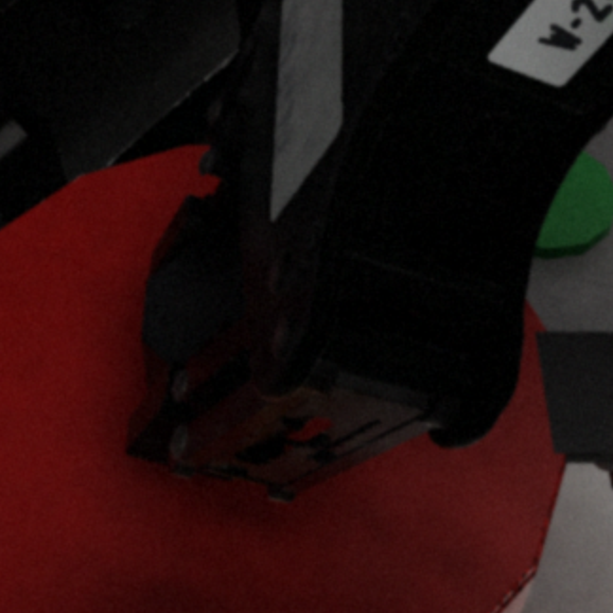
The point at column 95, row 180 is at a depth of 24.6 centimeters.
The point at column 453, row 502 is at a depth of 20.8 centimeters.
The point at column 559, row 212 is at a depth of 33.9 centimeters.
